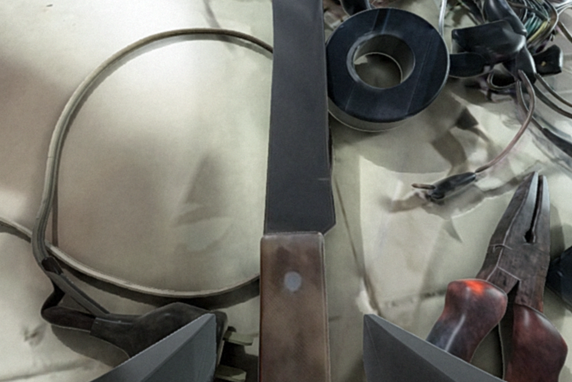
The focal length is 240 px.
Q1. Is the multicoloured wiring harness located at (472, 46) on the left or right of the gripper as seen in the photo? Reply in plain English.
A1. From the hand's current position, the multicoloured wiring harness located at (472, 46) is to the right.

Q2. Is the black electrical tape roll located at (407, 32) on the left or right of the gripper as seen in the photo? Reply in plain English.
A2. From the hand's current position, the black electrical tape roll located at (407, 32) is to the right.

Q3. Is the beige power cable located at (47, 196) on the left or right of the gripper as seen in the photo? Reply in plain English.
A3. From the hand's current position, the beige power cable located at (47, 196) is to the left.

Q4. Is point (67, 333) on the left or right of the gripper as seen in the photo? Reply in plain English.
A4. From the hand's current position, point (67, 333) is to the left.

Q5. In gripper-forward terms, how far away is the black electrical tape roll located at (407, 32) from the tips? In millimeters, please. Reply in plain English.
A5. In the pointing direction, the distance still to close between the jaws and the black electrical tape roll located at (407, 32) is 79 mm.

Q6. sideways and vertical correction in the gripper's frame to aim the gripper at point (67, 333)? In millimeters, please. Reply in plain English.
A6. The alignment correction needed for point (67, 333) in the gripper's own frame is 97 mm to the left and 31 mm down.

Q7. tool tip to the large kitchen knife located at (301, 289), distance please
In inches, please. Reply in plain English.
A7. Measured at the fingertips, my distance to the large kitchen knife located at (301, 289) is 1.1 in.

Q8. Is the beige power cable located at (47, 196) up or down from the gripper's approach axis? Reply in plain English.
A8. For pointing at the beige power cable located at (47, 196), the required vertical shift in gripper coordinates is up.

